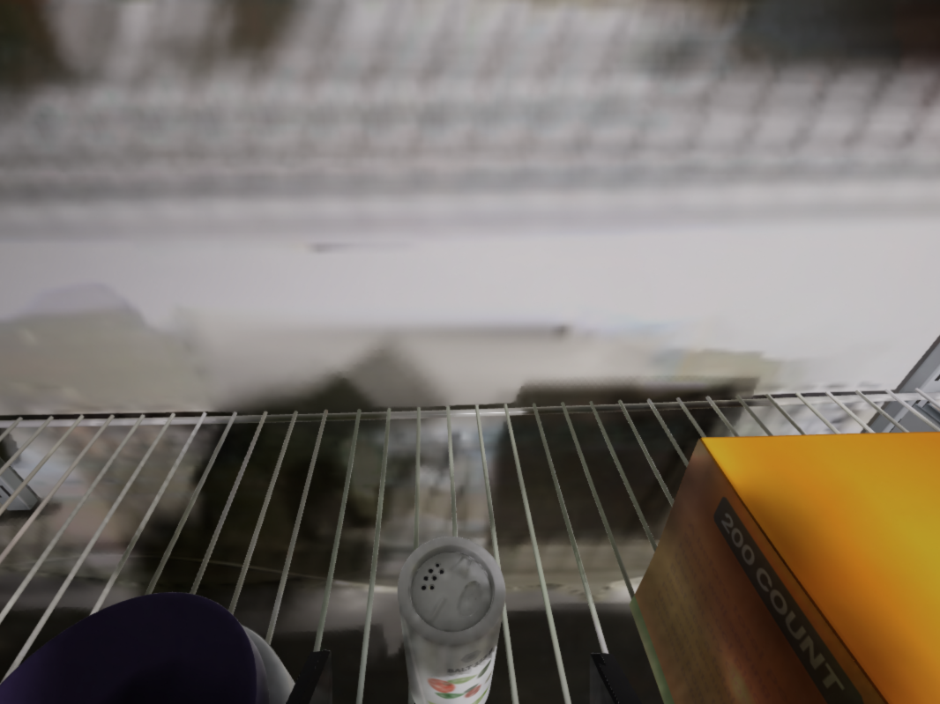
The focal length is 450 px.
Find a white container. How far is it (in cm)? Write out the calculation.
Location: (458, 623)
Endpoints: (401, 620), (501, 620)
Size in the image = 501 - 401 = 100 px
Physical size ≈ 3.7 cm
Distance from the camera = focal length × physical size / size in the image = 450 × 3.7 / 100 = 16.6 cm
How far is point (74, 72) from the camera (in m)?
0.248
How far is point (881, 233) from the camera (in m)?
0.316
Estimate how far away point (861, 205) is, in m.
0.303
